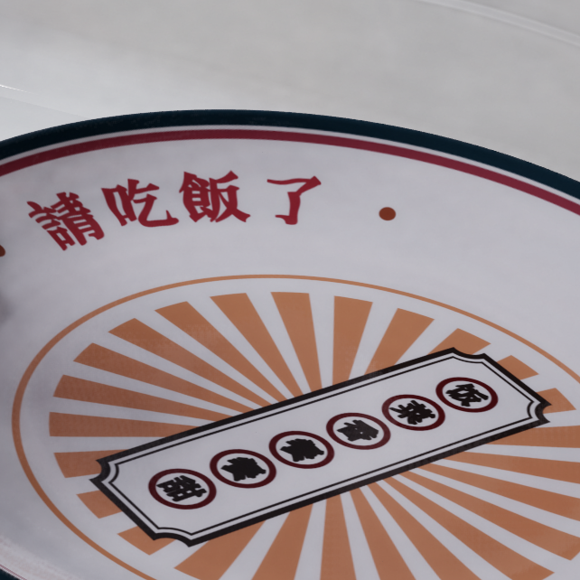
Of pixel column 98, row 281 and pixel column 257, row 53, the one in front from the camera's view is pixel column 98, row 281.
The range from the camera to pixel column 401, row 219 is 52.5 centimeters.
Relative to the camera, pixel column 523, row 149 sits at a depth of 65.7 centimeters.
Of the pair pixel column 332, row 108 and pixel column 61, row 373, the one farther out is pixel column 332, row 108.
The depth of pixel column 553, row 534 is 44.6 centimeters.
